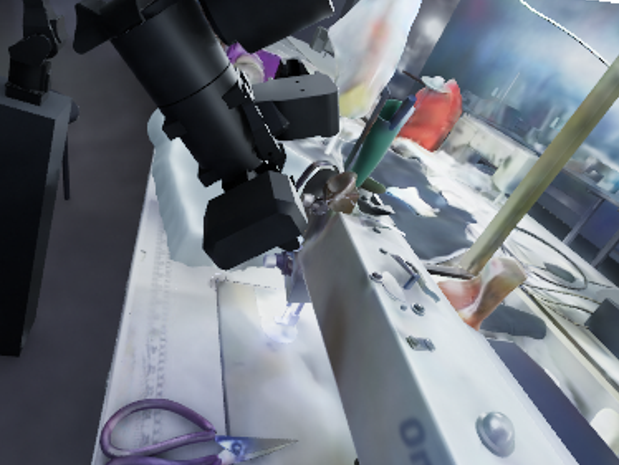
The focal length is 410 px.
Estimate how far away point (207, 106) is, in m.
0.254
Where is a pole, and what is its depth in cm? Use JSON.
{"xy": [518, 206], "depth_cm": 86.0}
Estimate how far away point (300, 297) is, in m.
0.496
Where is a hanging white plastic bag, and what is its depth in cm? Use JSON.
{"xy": [384, 25], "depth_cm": 98.0}
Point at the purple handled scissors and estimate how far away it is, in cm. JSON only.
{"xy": [153, 464], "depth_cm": 35.3}
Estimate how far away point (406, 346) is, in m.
0.278
